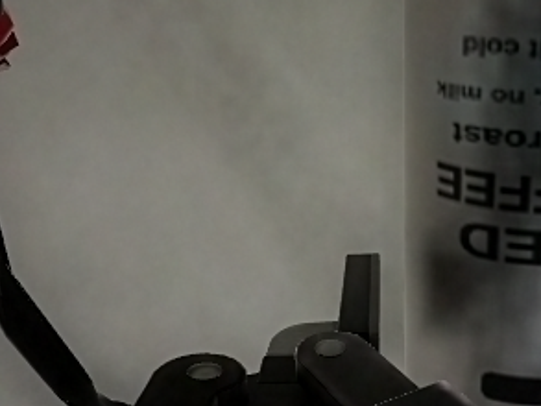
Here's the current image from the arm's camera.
The distance from the camera to the point at column 87, row 397 is 4.6 inches.
The distance from the camera to the point at column 359, row 368 is 4.3 inches.
The distance from the camera to the point at column 420, row 213 is 5.8 inches.
The distance from the camera to the point at column 322, row 384 is 4.2 inches.
The distance from the camera to the point at column 408, row 336 is 6.5 inches.
The distance from the camera to the point at column 506, row 189 is 5.1 inches.
